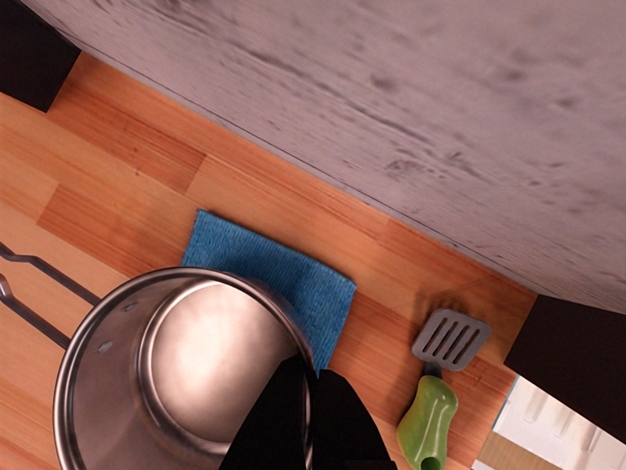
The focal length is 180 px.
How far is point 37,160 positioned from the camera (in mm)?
116

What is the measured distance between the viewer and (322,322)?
0.105 meters

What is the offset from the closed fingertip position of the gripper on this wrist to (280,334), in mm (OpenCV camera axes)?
(-16, -13, 16)

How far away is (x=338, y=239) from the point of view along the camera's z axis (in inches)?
4.44

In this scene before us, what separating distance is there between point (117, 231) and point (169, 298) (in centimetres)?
6.4

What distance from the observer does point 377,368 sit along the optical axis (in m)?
0.111

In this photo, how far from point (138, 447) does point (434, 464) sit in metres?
0.142

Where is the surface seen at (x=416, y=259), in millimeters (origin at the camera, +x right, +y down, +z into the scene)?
(64, 15, 112)

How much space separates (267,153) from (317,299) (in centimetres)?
9.4

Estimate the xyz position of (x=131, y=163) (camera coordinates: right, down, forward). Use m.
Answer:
(-0.115, -0.045, 0.115)

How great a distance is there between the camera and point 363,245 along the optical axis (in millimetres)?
113

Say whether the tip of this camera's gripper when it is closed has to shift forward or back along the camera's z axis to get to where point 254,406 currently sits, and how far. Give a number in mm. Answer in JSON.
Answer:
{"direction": "back", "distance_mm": 25}

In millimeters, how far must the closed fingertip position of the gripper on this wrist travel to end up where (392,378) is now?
65

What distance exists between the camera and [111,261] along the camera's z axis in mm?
114

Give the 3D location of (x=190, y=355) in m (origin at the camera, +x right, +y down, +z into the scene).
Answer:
(-0.062, 0.061, 0.092)

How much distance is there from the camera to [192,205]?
0.114 m

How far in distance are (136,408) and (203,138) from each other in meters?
0.147

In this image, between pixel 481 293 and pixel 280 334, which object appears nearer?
pixel 280 334

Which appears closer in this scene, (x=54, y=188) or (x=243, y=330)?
(x=243, y=330)

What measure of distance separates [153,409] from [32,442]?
10.2cm

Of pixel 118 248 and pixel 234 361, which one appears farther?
pixel 118 248

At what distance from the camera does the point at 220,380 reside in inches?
3.57

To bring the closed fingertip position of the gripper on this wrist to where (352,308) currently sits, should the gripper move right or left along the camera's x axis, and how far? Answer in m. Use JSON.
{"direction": "right", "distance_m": 0.025}

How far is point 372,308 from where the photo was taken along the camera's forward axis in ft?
0.366

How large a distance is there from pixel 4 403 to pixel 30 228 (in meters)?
0.108
